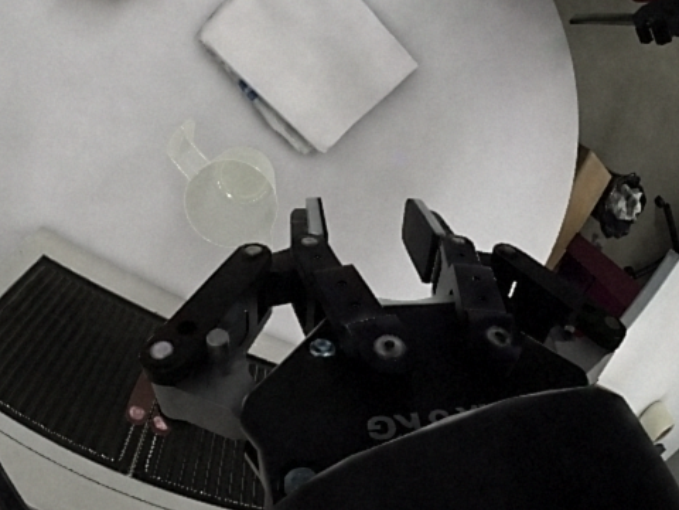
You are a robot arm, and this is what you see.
- Up or down, in the image from the gripper's camera, to point the fingers at the white folded cloth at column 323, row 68?
- Up
- can u tell if the clear measuring cup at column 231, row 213 is left or right of gripper
- Left
- Find the left/right offset of the point at column 402, row 206 relative to the tips of the gripper.
- Right by 0.095 m
